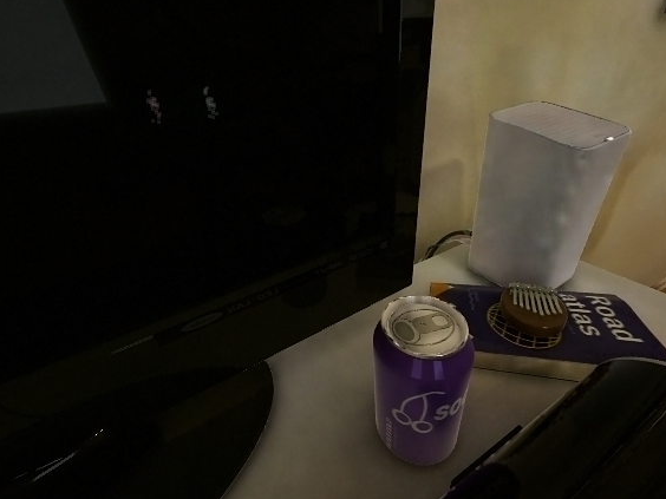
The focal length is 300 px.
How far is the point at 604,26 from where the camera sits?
511 mm

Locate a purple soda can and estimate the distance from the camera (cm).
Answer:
[403,350], 18.3 cm

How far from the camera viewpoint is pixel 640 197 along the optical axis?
0.870 meters

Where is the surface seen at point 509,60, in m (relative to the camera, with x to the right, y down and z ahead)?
(0.265, -0.286, 0.450)

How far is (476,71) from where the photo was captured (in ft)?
1.414

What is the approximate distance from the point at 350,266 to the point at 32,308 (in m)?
0.229

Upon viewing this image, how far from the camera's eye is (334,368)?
318 millimetres

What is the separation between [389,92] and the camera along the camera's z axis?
0.234m

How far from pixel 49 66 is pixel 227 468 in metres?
0.286

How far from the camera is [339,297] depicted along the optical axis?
299mm

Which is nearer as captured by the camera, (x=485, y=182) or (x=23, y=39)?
(x=23, y=39)

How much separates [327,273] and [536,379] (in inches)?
8.68

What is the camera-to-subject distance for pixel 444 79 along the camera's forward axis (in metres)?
0.412

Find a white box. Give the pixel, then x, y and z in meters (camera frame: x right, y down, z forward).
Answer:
(557,189), at (0.220, -0.060, 0.300)

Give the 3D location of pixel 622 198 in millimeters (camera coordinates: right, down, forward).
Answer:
(768, -138, 823)

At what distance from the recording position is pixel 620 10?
1.680ft

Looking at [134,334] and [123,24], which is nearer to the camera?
[123,24]

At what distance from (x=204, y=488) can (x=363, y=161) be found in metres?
0.288

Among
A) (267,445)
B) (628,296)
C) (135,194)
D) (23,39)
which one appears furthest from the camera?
(628,296)
